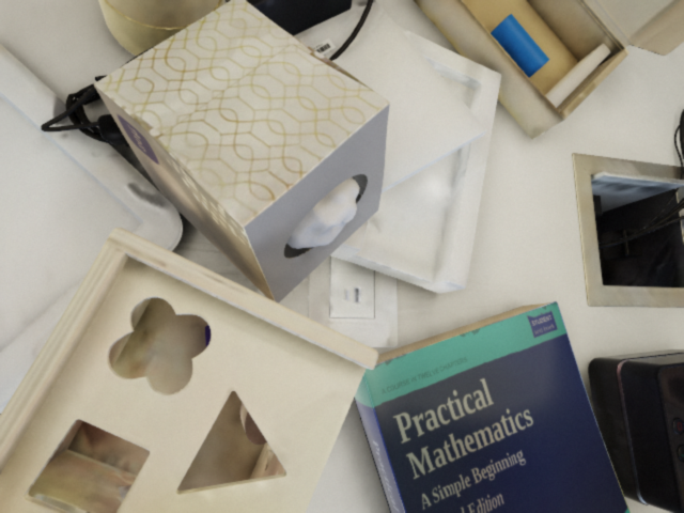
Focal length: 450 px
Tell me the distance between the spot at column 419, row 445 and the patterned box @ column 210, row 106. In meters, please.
0.265
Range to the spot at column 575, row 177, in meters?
0.462
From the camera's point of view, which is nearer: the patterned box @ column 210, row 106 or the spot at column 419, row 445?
patterned box @ column 210, row 106
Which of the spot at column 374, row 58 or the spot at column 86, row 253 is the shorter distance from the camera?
spot at column 86, row 253
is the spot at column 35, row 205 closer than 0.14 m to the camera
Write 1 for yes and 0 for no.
0
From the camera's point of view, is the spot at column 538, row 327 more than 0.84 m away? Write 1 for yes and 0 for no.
0
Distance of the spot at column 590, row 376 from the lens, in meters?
0.421
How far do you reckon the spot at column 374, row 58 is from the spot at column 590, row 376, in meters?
0.352
